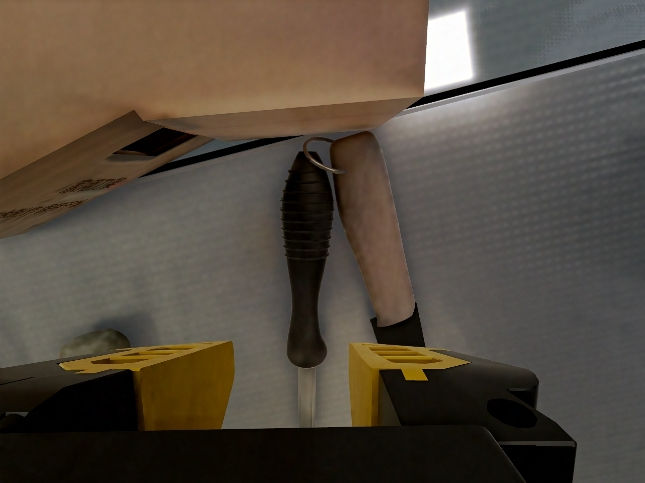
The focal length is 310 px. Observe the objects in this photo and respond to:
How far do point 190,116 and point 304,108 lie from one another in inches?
1.11

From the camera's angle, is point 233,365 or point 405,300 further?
point 405,300

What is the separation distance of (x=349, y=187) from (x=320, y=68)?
0.061 meters

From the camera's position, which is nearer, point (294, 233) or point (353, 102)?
point (353, 102)

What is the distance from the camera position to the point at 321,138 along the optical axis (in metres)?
0.142

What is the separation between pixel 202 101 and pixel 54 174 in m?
0.057

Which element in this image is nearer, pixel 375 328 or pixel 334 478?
pixel 334 478

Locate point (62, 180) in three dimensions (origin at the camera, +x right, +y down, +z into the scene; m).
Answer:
(-0.086, -0.020, 0.103)

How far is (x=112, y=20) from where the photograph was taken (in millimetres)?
72

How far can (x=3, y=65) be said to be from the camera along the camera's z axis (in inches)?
2.93

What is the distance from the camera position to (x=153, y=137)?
0.365 ft

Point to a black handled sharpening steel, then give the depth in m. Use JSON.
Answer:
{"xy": [300, 216], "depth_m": 0.132}

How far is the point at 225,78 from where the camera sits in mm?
75

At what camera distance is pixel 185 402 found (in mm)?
71

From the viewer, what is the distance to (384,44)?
0.241 feet

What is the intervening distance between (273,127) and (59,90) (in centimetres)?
5.7

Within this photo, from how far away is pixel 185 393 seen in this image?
7.1 centimetres

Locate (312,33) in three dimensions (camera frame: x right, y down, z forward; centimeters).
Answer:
(-0.2, -4.8, 7.3)
